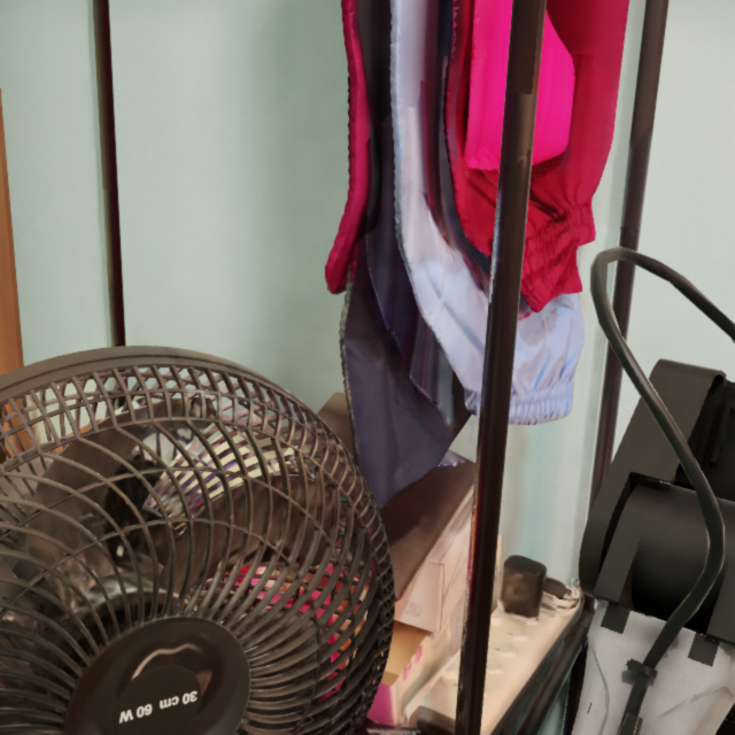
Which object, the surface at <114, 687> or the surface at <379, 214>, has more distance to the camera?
the surface at <379, 214>

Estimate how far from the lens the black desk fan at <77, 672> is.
51.3 centimeters

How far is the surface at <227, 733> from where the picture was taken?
57.0 centimeters

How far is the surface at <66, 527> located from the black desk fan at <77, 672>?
8.2 centimeters

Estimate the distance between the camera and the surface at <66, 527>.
55.7 centimeters

